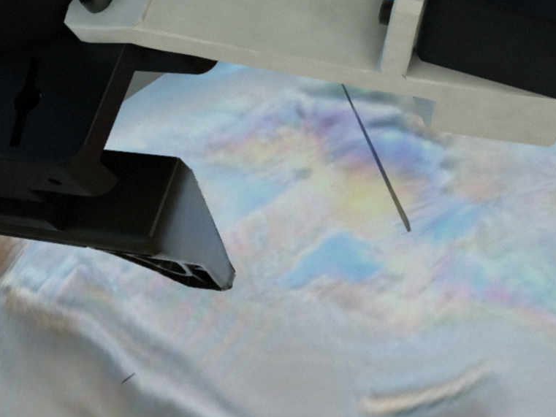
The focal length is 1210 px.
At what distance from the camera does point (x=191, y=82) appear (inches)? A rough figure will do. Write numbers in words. Seventeen inches.
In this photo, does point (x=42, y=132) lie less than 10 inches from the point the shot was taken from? Yes.
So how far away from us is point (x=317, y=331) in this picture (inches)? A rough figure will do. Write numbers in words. Fourteen inches.
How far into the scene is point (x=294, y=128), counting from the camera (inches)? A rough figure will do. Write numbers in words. Fifteen inches.
